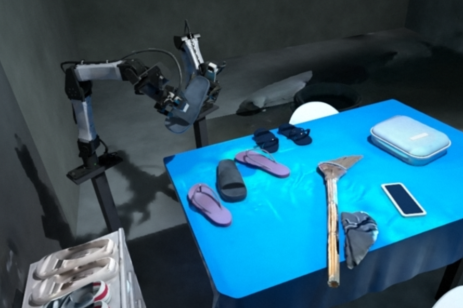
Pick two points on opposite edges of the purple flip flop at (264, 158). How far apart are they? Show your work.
True span ≈ 8.9 cm
Edges: (260, 170), (267, 151)
Apparent span = √((267 - 260)² + (170 - 151)²) = 20 px
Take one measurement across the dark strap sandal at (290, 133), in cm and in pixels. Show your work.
True span ≈ 17.2 cm
Edges: (278, 130), (312, 139)
Apparent span = √((312 - 278)² + (139 - 130)²) = 35 px
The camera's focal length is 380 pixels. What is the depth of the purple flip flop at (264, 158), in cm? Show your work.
Distance = focal length · true span / apparent span = 380 · 8.9 / 20 = 169.1 cm
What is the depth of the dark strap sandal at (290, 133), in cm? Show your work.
Distance = focal length · true span / apparent span = 380 · 17.2 / 35 = 186.7 cm
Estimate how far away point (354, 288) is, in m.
1.266
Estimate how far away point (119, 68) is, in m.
1.310
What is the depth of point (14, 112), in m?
1.773
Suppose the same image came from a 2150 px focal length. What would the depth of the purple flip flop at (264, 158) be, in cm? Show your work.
Distance = focal length · true span / apparent span = 2150 · 8.9 / 20 = 956.8 cm
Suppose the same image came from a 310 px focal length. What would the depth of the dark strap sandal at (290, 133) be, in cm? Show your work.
Distance = focal length · true span / apparent span = 310 · 17.2 / 35 = 152.3 cm
